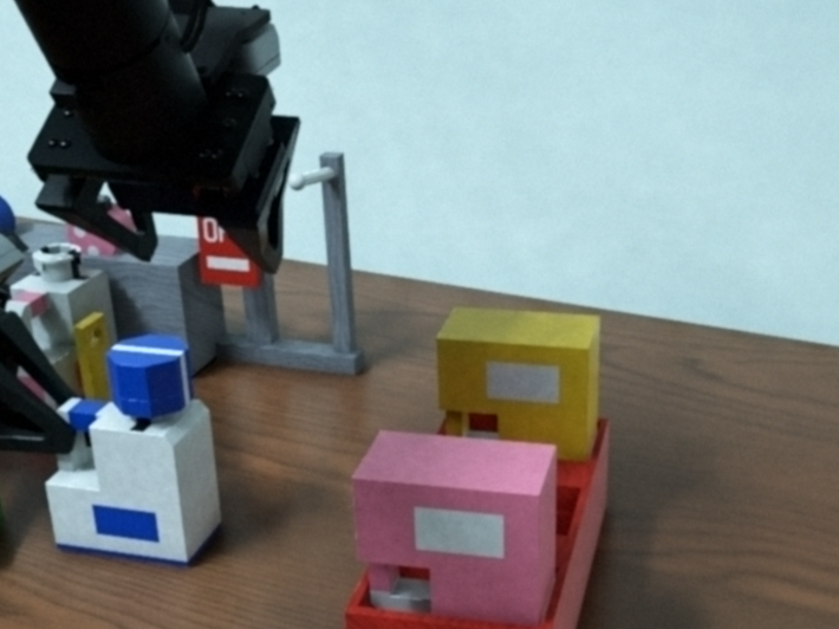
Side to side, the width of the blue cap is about 44 mm.
